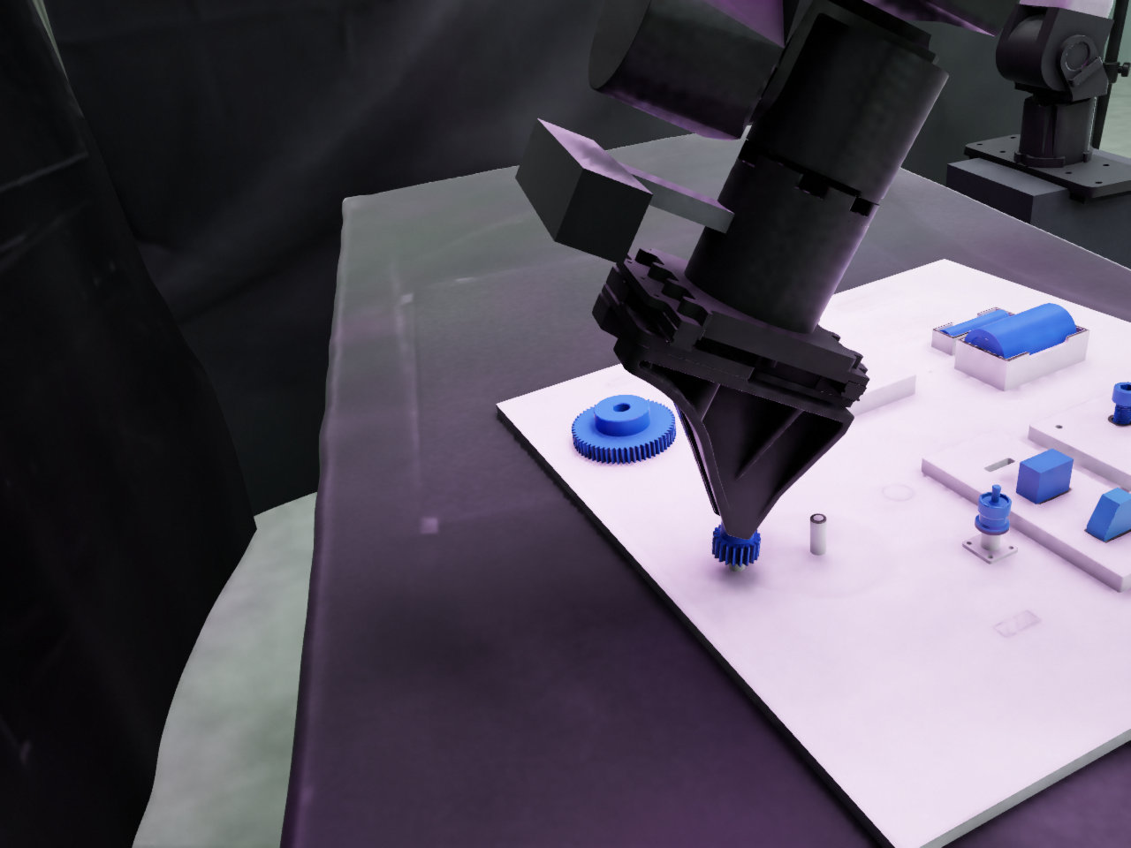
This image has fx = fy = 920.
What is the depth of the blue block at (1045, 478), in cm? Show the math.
True span ≈ 2.1 cm
Opposite edges: (1036, 454), (1053, 496)
Apparent span = √((1053 − 1036)² + (496 − 454)²) = 45 px
Depth = focal length × true span / apparent span = 920 × 2.1 / 45 = 42.9 cm
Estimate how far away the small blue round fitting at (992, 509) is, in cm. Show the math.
True span ≈ 2.3 cm
Opposite edges: (991, 535), (995, 484)
Apparent span = √((995 − 991)² + (535 − 484)²) = 51 px
Depth = focal length × true span / apparent span = 920 × 2.3 / 51 = 41.5 cm
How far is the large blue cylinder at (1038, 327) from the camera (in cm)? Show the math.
True span ≈ 5.9 cm
Opposite edges: (983, 348), (1071, 316)
Apparent span = √((1071 − 983)² + (348 − 316)²) = 94 px
Depth = focal length × true span / apparent span = 920 × 5.9 / 94 = 57.7 cm
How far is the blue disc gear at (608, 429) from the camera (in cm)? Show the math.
True span ≈ 6.2 cm
Opposite edges: (571, 429), (675, 429)
Apparent span = 675 − 571 = 104 px
Depth = focal length × true span / apparent span = 920 × 6.2 / 104 = 54.8 cm
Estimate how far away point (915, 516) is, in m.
0.45
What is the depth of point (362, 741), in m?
0.38
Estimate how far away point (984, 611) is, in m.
0.39
